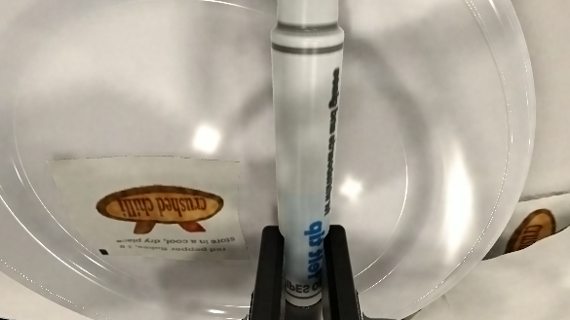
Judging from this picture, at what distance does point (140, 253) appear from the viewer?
12.3cm

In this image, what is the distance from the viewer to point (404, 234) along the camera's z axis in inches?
4.36

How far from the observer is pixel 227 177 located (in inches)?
3.93

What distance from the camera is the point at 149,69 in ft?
0.275

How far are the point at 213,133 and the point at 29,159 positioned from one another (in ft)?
0.201

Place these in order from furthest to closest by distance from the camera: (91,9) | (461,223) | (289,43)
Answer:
(461,223) > (91,9) > (289,43)

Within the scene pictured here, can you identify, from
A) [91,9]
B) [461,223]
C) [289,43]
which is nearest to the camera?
[289,43]

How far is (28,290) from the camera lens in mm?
151

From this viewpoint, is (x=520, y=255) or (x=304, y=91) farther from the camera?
(x=520, y=255)

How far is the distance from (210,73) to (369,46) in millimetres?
40

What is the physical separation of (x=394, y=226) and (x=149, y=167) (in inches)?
3.42

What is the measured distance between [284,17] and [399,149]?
56 millimetres

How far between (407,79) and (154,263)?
0.394 feet

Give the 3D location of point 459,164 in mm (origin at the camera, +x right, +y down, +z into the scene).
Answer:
(51, 2, 87)

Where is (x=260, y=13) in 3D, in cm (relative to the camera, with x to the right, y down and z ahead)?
(-0.5, -3.3, 7.5)

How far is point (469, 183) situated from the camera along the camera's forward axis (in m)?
0.090

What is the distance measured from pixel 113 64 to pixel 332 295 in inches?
3.10

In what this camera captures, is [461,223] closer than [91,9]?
No

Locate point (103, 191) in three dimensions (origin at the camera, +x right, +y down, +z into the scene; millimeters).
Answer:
(-59, 11, 105)

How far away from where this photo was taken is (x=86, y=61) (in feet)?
0.275

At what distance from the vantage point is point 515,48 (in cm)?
6.6

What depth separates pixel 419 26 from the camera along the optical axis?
0.067 metres

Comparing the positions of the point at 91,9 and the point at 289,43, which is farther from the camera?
the point at 91,9
